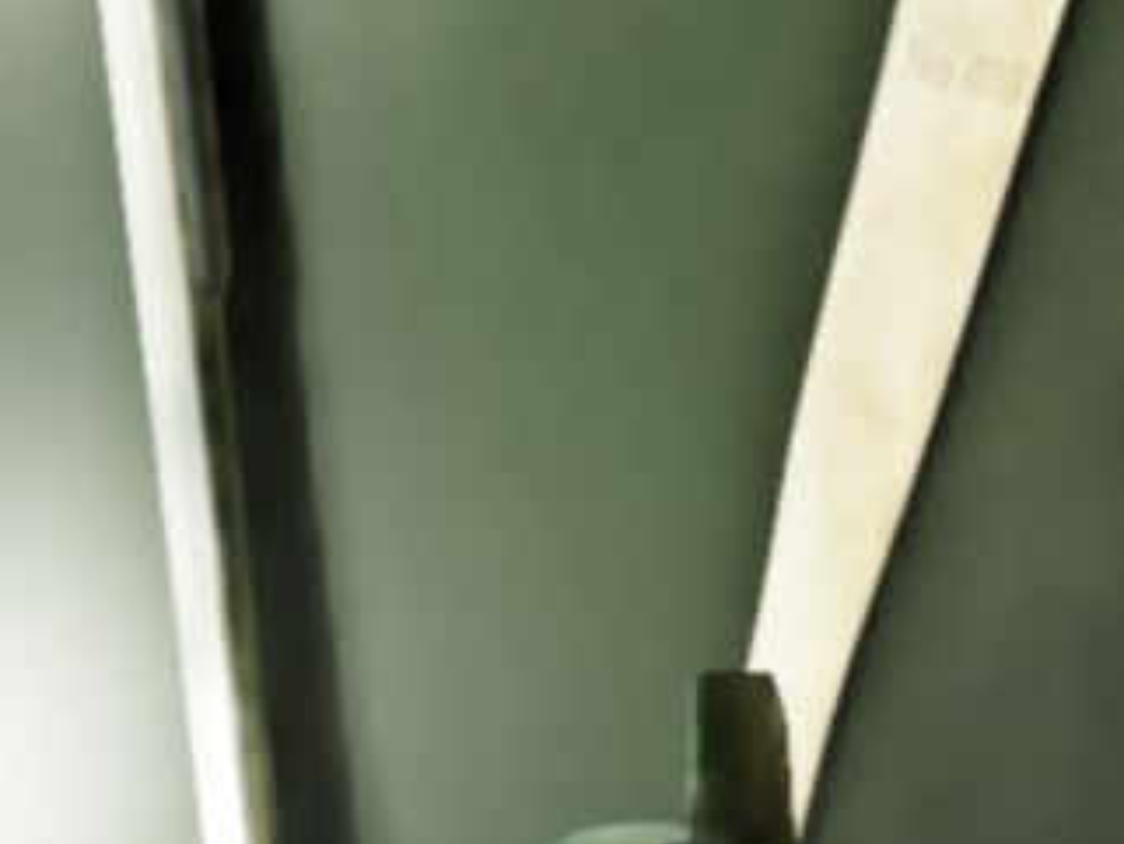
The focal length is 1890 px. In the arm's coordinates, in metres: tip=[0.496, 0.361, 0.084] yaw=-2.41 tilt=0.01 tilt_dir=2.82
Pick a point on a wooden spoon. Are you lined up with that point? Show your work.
Wooden spoon: pixel (912, 215)
Where the gripper would land: (847, 477)
Error right in the image: about 0.006 m
Error up in the image: about 0.036 m
Image right, in the arm's axes = (cos(yaw), sin(yaw)) = (cos(-2.41), sin(-2.41)) = (-0.744, -0.668)
Image up, in the arm's axes = (-sin(yaw), cos(yaw)) = (0.668, -0.744)
Move = error right * image right + error up * image up = 0.006 * (-0.744, -0.668) + 0.036 * (0.668, -0.744) = (0.020, -0.031) m
Target = tip + move = (0.496, 0.361) + (0.020, -0.031) = (0.516, 0.330) m
Length of the move = sqrt(0.020^2 + (-0.031)^2) = 0.037 m
Lined up (within 0.02 m)? 0.037 >= 0.02, so no
